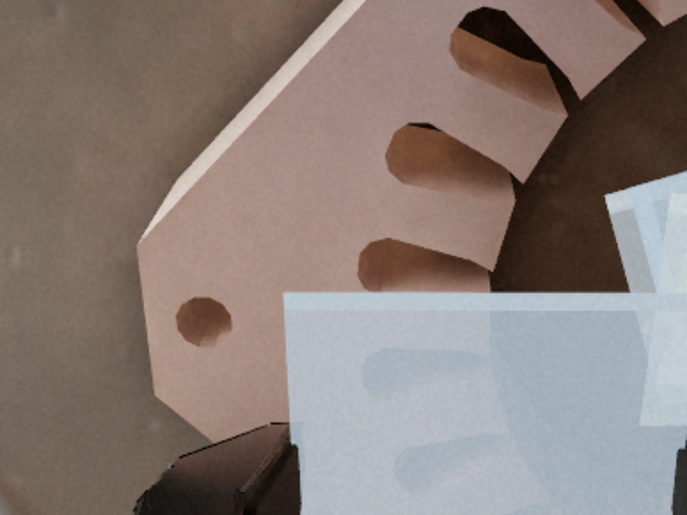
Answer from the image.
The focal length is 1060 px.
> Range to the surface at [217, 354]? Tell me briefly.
Roughly 126 mm from the viewpoint.
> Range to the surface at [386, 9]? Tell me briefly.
Roughly 108 mm from the viewpoint.
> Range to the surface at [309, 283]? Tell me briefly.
Roughly 121 mm from the viewpoint.
